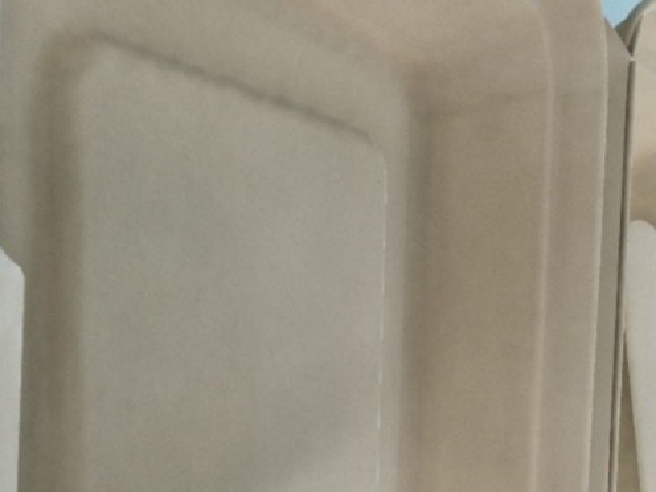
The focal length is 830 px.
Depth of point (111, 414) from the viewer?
About 0.091 m.
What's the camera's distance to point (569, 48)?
Roughly 0.163 m.
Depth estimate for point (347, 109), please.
That's 0.143 m.
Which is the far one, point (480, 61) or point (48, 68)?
Point (480, 61) is further away.
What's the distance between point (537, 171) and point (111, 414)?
Estimated: 0.102 m.
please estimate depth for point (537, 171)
Point (537, 171) sits about 0.162 m away.
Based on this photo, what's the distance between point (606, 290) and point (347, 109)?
Looks like 0.066 m.
